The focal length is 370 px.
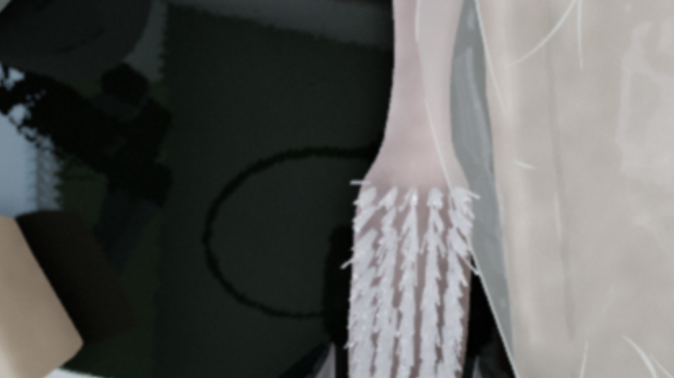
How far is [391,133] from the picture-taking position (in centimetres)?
9.8

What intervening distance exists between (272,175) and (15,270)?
8.1cm

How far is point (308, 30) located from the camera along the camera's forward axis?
11.0cm

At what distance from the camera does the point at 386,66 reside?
0.105m

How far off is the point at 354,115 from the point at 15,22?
0.103 m

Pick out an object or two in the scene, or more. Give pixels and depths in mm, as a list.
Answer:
- pink scrub brush [396,341]: 101 mm

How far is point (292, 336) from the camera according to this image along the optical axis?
4.61 inches

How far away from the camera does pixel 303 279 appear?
0.377ft

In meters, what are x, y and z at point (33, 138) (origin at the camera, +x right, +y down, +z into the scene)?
(-0.090, -0.014, 0.131)

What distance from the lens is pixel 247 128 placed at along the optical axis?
116mm

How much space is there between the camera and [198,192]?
0.396 ft

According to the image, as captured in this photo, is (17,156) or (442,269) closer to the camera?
(442,269)

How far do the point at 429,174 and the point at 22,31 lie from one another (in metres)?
0.126

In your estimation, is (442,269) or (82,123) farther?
(82,123)

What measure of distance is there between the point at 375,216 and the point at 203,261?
0.058 metres

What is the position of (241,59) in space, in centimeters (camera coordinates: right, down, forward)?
(-2.6, -3.6, 11.5)

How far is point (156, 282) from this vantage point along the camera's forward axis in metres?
0.126

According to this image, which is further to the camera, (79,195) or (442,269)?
(79,195)
